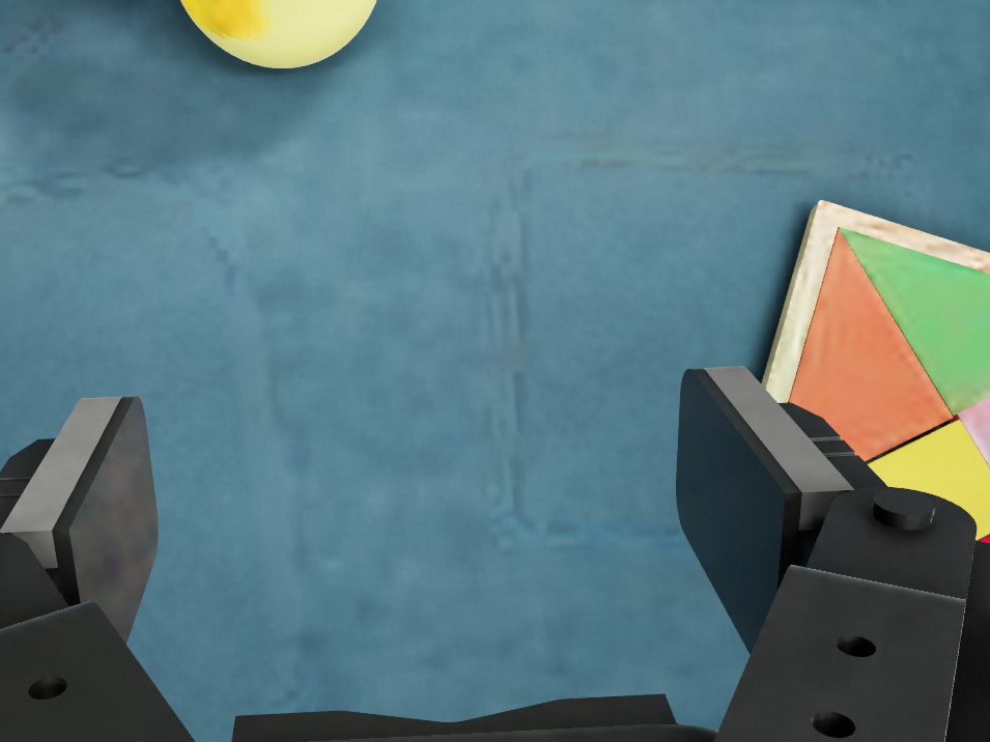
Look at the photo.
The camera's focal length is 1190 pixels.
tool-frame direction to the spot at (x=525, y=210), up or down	down
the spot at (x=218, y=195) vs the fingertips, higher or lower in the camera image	higher
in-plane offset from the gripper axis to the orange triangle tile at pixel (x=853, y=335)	right 15.3 cm, down 6.3 cm
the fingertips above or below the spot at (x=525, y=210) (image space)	below
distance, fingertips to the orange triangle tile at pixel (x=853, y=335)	27.9 cm
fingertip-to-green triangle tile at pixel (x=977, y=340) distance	30.1 cm
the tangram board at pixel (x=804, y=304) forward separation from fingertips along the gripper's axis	23.2 cm
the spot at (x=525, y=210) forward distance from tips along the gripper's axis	26.3 cm
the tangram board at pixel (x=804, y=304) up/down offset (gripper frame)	down 5.4 cm
